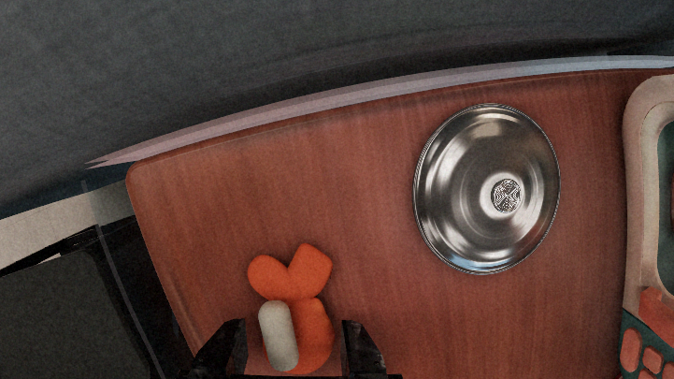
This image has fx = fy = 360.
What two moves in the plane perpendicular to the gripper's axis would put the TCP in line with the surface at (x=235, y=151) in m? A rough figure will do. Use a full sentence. Lining the jaws up with the surface at (x=235, y=151) requires a translation of 0.03 meters to the left and 0.10 meters up.
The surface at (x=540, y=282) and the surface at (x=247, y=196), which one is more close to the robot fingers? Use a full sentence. In the comparison of the surface at (x=540, y=282) and the surface at (x=247, y=196), the gripper's nearest is the surface at (x=247, y=196).
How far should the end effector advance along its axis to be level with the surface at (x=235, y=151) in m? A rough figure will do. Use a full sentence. Depth-wise, along the approach, the surface at (x=235, y=151) lies in front of the fingers by 0.01 meters.
